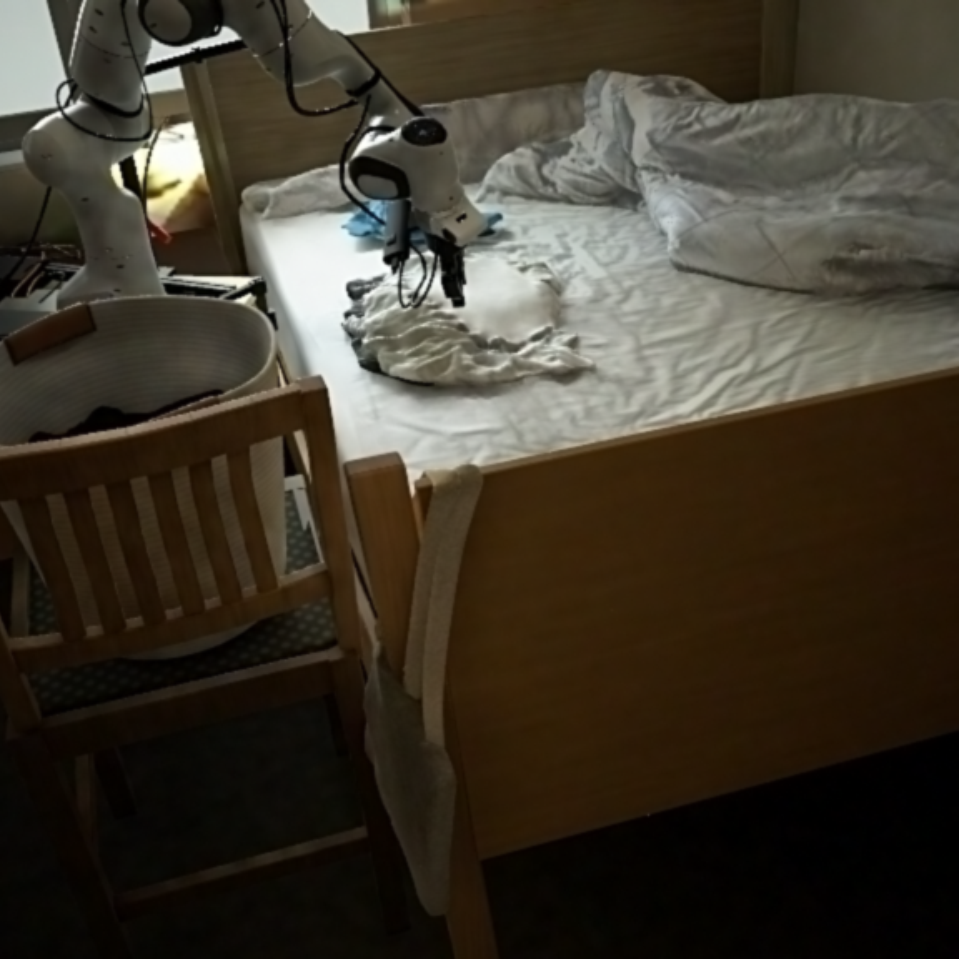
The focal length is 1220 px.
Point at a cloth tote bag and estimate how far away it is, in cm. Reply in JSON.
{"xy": [415, 790], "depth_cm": 144.6}
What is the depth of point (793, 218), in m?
2.430
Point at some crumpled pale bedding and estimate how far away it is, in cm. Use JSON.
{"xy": [330, 192], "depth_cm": 291.6}
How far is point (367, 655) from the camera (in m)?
2.031
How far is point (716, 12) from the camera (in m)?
3.199
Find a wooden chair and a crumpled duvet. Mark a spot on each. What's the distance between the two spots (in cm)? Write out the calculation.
Wooden chair: at (302, 638), depth ≈ 172.6 cm
Crumpled duvet: at (766, 212), depth ≈ 248.5 cm
Offset in the image plane ≈ 113.3 cm
Depth offset = 248.5 − 172.6 = 75.9 cm
Total distance = √(offset in the image plane² + depth offset²) = √(113.3² + 75.9²) = 136.4 cm
